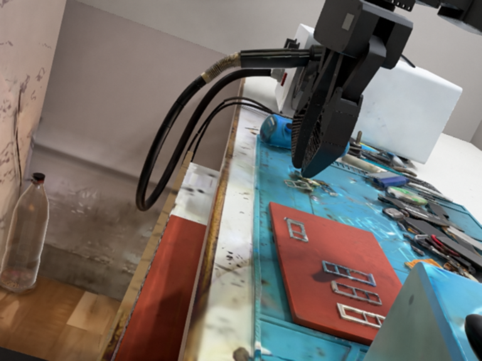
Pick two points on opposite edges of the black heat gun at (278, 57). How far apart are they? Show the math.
Physical span: about 2.9 cm
Endpoints: (278, 48), (280, 68)
Span in the image = sqrt((280 - 278)^2 + (68 - 48)^2) = 20 px
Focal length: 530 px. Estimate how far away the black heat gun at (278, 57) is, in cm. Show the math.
Depth = focal length * physical span / span in the image = 530 * 2.9 / 20 = 76.8 cm
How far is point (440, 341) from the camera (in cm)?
18.7
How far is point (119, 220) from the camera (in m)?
1.46
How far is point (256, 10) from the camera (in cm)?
125.5
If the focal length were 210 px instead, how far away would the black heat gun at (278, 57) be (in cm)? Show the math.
Depth = focal length * physical span / span in the image = 210 * 2.9 / 20 = 30.4 cm
